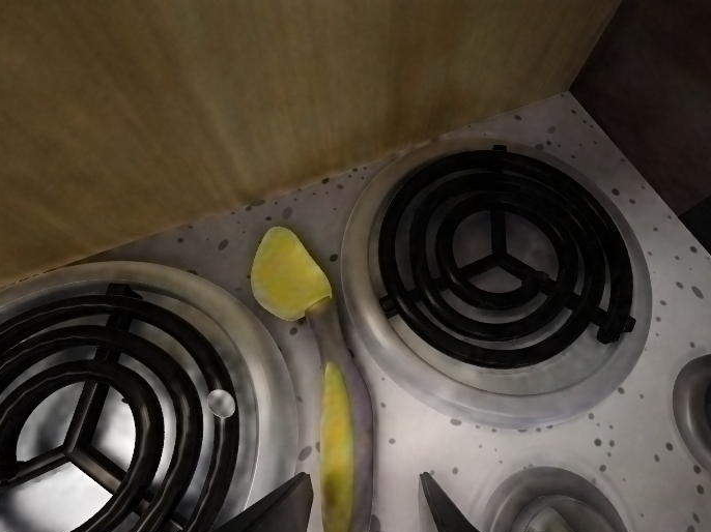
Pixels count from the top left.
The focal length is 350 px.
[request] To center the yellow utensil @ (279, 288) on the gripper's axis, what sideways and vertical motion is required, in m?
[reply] Left 0.039 metres, up 0.031 metres.
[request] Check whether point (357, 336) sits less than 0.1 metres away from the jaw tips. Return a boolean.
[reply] True
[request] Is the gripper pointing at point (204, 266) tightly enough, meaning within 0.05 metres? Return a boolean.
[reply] False
